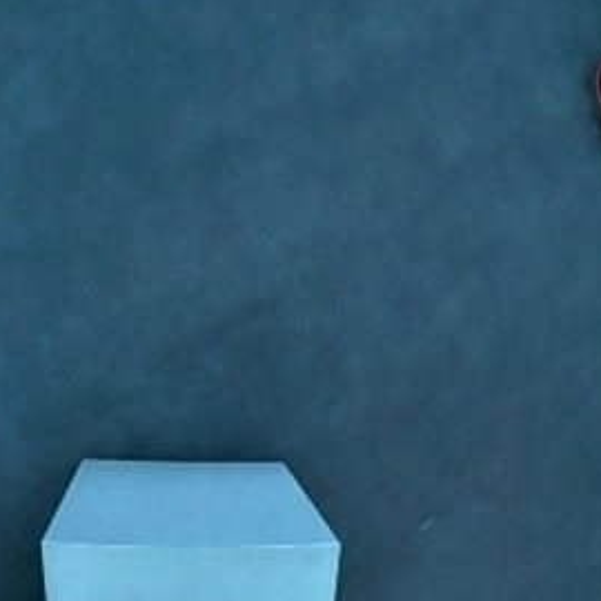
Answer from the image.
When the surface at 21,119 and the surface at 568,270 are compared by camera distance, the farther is the surface at 568,270.
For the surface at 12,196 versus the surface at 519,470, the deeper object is the surface at 519,470.
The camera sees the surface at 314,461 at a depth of 20.0 centimeters.
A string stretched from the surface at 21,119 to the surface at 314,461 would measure 15.7 centimeters.
